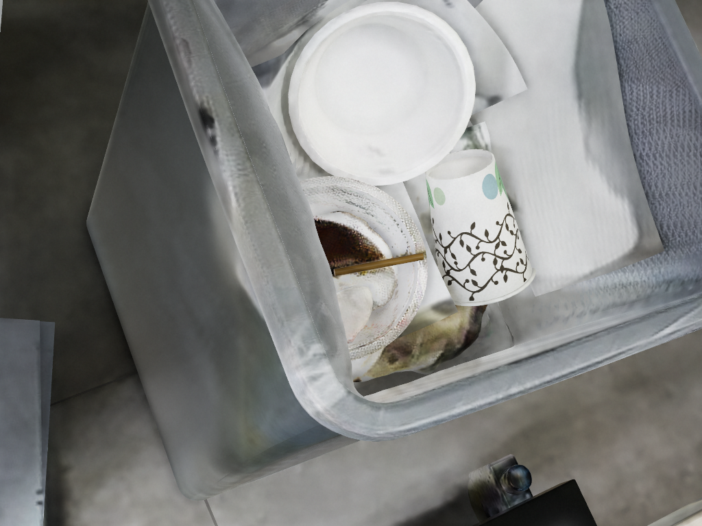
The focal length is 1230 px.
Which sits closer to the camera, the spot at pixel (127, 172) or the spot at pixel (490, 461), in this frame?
Of the spot at pixel (127, 172) and the spot at pixel (490, 461), the one in front from the camera's view is the spot at pixel (127, 172).
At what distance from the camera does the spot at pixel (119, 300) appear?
Measured from the camera, the spot at pixel (119, 300) is 1262 millimetres away.
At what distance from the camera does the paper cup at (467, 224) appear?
The distance from the camera to the paper cup at (467, 224) comes out to 1021 millimetres.
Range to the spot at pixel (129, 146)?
By my estimate, the spot at pixel (129, 146) is 1050 millimetres from the camera.
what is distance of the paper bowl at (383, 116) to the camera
The paper bowl at (383, 116) is at a depth of 1066 millimetres.
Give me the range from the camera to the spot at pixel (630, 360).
Along the camera's viewing axis, the spot at pixel (630, 360) is 1488 millimetres out.
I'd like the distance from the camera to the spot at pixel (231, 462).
The distance from the camera to the spot at pixel (231, 462) comes out to 1056 millimetres.
